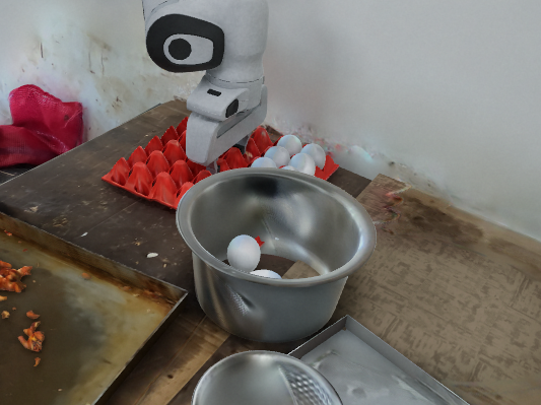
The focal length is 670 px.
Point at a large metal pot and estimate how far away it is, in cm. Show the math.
Pixel: (329, 235)
Endpoints: (184, 193), (339, 296)
Size in pixels = sqrt((339 - 184)^2 + (296 - 193)^2) = 186 px
Real size: about 23.4 cm
Distance = focal length * real size / size in pixels = 670 * 23.4 / 186 = 84.3 cm
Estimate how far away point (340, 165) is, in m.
1.223
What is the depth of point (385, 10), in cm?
105.0
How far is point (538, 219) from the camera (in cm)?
106.3
